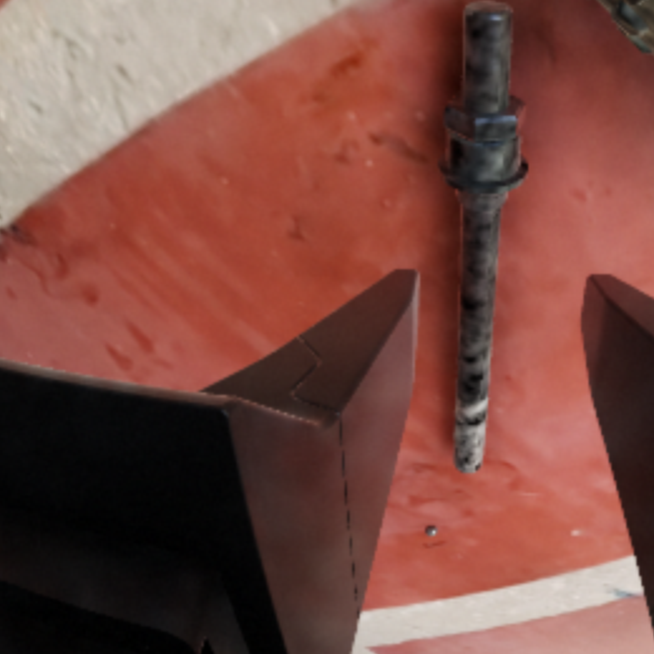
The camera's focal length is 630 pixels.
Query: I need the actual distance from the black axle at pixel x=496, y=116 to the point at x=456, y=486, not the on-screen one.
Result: 14.5cm
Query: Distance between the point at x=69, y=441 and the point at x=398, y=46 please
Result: 10.4cm
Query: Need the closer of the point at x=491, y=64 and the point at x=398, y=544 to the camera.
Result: The point at x=491, y=64
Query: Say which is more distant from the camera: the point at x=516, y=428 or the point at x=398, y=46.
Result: The point at x=516, y=428
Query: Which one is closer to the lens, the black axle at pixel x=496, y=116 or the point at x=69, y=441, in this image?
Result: The point at x=69, y=441
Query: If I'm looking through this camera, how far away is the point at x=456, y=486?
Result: 21.6cm
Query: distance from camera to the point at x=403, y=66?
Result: 11.9cm
